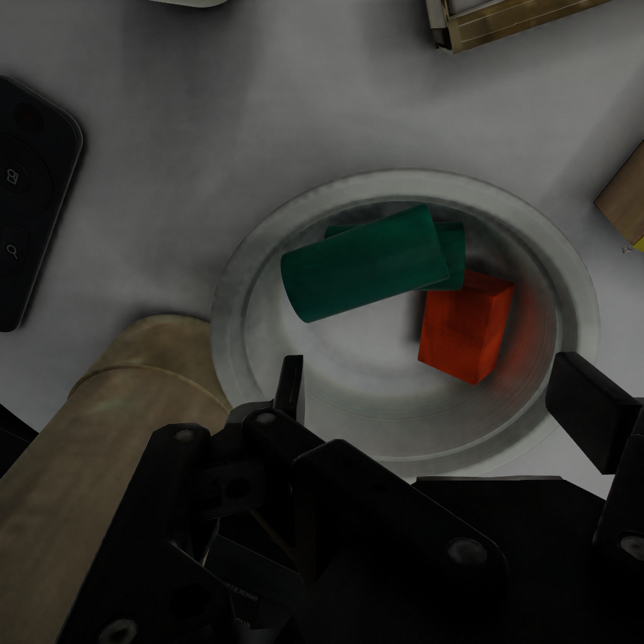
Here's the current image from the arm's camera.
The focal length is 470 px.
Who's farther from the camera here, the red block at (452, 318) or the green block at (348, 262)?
I think the red block.
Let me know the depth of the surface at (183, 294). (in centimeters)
It's roughly 25.9 centimeters from the lens.
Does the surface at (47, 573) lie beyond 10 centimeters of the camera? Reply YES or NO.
YES
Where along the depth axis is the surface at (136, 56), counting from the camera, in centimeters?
Close to 20.0 centimeters.
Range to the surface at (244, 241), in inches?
Looks like 6.8 inches.
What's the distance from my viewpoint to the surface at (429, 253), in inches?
The camera is 6.6 inches from the surface at (429, 253).
